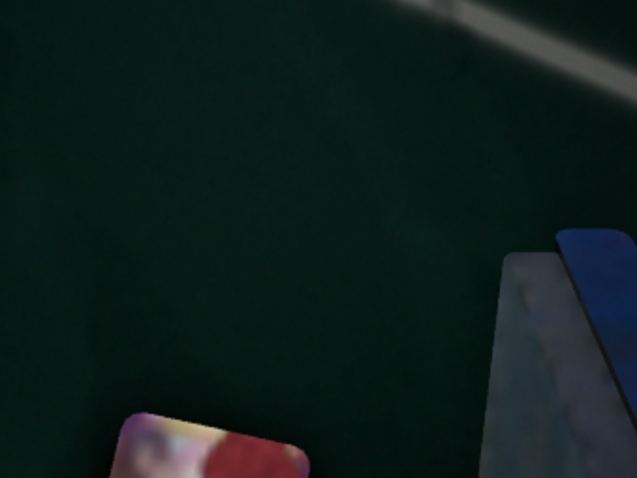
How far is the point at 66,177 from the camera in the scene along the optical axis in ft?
0.410

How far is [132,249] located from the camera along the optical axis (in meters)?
0.124

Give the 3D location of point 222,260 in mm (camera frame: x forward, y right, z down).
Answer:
(124, -9, 2)

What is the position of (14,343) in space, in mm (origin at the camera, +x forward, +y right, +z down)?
(121, -28, 10)

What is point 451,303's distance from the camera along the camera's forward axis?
0.409 feet

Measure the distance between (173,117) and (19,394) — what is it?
3.0 cm

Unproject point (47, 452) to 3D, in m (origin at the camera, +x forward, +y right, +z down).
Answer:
(0.119, -0.024, 0.019)

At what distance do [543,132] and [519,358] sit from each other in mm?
57

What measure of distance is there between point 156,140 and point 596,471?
7.3 centimetres

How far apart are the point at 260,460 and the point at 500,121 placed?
1.57 inches

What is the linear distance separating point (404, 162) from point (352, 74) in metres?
0.010

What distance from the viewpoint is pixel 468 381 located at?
0.123m

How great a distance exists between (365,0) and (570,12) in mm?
20

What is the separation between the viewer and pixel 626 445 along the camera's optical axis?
0.209 feet

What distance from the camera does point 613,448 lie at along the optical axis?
0.208 feet

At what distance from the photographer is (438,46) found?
0.131 metres

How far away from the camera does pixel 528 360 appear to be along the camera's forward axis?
0.241 feet

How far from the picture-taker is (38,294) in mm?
122
